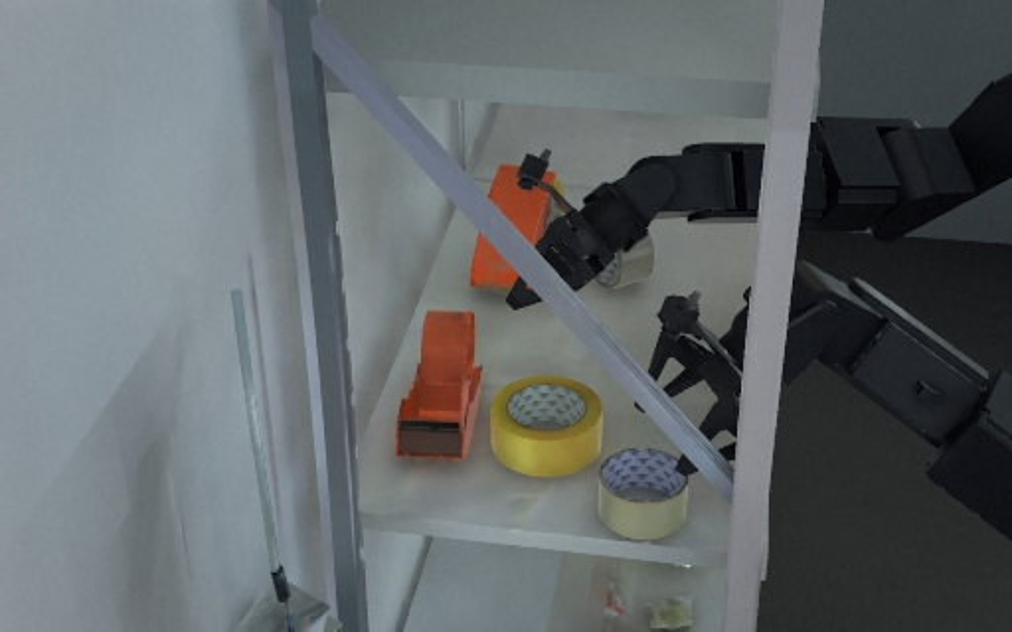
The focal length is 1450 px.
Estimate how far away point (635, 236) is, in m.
1.458
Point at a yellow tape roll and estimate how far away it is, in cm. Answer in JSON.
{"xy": [554, 405], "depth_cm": 149.1}
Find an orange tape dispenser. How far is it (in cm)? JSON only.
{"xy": [449, 403], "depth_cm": 152.2}
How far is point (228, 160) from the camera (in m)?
1.099
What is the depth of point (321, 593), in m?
1.473
